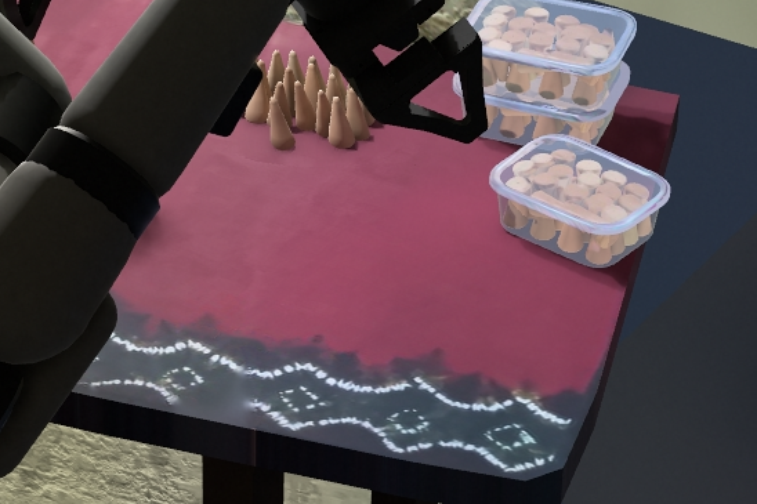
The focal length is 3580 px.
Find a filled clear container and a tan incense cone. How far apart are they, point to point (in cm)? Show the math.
Filled clear container: at (585, 95), depth: about 254.7 cm
Tan incense cone: at (339, 122), depth: about 257.6 cm
Offset in the image plane: about 17.6 cm
Depth offset = 257.6 - 254.7 = 2.9 cm
Distance = sqrt(offset in the image plane^2 + depth offset^2) = sqrt(17.6^2 + 2.9^2) = 17.8 cm
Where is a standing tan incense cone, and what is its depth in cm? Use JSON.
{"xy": [321, 129], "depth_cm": 259.2}
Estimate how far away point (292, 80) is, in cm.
260.6
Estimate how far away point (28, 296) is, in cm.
161.5
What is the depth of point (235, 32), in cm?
166.0
